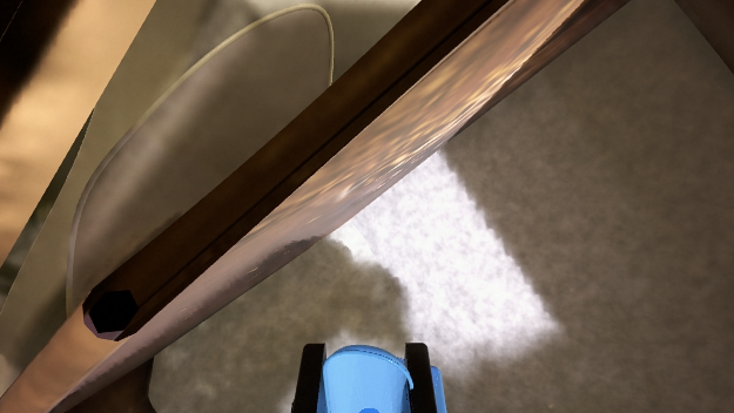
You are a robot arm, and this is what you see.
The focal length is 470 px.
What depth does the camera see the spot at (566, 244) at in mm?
The camera is 193 mm from the spot at (566, 244).
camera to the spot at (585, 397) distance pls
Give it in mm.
204 mm.
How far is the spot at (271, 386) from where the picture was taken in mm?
The spot at (271, 386) sits about 237 mm away.
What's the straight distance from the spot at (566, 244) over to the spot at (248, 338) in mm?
Straight line: 155 mm.
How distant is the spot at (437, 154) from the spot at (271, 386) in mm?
Around 141 mm.
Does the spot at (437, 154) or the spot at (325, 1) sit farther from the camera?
The spot at (325, 1), it's more distant.
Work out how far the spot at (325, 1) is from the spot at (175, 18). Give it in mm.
About 78 mm, straight-line.
